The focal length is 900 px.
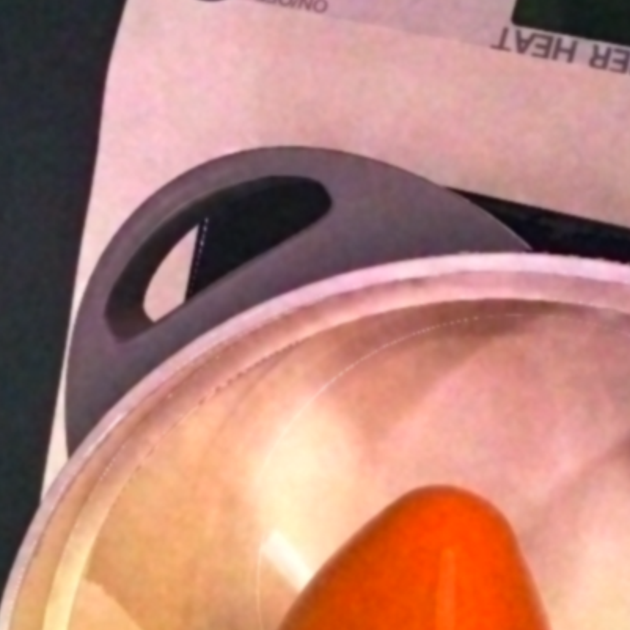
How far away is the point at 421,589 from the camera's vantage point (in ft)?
0.258

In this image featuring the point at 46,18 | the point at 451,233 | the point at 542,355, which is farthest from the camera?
the point at 46,18

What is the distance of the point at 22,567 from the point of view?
0.326 ft

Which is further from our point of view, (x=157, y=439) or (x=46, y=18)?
(x=46, y=18)

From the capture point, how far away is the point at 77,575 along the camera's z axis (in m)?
0.107

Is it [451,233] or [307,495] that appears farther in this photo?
[307,495]

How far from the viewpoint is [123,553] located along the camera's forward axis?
0.120 m

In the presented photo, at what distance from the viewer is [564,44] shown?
13.7 centimetres

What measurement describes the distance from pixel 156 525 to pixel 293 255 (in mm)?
52

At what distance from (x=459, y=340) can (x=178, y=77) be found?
64mm

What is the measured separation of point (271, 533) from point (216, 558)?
0.010 metres

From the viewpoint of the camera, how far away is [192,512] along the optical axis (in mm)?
145

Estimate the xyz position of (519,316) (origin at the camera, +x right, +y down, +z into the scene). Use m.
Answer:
(0.031, 0.000, 0.137)

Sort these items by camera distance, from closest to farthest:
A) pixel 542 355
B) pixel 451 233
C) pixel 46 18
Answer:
pixel 451 233
pixel 542 355
pixel 46 18

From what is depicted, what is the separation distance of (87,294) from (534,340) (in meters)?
0.068

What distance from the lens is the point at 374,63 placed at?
5.67 inches

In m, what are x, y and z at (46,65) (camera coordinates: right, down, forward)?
(-0.057, -0.053, 0.197)

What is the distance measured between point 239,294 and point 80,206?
109 millimetres

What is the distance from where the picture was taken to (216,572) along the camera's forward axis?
0.500ft

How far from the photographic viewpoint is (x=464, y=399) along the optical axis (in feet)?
0.463

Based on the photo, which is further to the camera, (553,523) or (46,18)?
(46,18)

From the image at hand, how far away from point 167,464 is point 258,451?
0.109 feet

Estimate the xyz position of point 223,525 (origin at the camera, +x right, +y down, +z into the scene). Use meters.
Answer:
(-0.015, 0.036, 0.152)
